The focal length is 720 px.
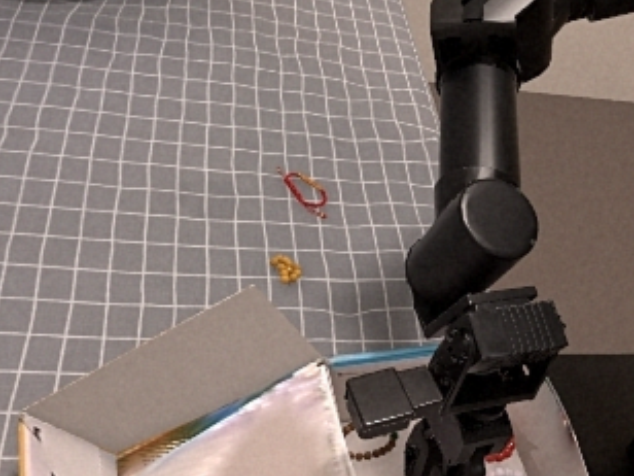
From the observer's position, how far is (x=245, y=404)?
0.74 meters

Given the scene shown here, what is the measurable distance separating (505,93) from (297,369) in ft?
1.11

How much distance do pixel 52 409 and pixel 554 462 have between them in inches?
19.94

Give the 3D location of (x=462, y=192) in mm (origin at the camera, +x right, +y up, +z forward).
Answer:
(118, 36, 581)

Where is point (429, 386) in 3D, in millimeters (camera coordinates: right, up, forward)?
(94, -124, 587)

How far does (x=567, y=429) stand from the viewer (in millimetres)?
711

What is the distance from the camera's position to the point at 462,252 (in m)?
0.58

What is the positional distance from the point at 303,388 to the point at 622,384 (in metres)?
0.81

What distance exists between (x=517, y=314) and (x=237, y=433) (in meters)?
0.32

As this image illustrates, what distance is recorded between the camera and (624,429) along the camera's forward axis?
3.923 feet

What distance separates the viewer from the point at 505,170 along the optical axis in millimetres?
618

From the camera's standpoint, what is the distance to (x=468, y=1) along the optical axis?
0.68 m

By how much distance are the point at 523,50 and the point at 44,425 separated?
58.3cm

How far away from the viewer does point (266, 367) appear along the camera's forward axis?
726 millimetres

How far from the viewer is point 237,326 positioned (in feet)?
2.24

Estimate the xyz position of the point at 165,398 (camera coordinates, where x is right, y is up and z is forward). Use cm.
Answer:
(-14.7, -15.9, 72.3)

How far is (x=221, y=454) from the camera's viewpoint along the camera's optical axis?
715 mm
